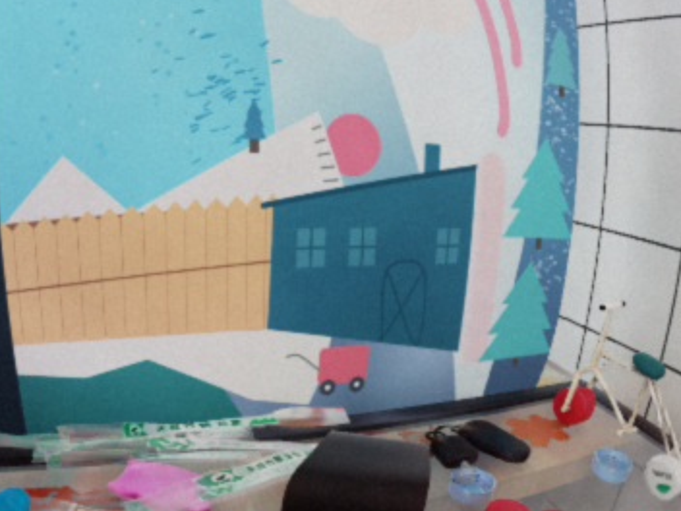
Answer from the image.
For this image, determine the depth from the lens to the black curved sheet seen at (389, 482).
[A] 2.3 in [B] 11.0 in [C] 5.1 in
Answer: B
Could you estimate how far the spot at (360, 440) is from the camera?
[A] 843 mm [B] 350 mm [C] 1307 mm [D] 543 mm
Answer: B
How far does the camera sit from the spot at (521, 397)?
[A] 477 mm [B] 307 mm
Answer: A
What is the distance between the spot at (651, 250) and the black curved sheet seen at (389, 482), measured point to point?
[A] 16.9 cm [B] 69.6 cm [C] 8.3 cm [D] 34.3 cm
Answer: D
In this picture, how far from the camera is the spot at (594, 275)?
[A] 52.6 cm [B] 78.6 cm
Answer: A
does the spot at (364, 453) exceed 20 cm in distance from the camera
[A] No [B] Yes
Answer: B
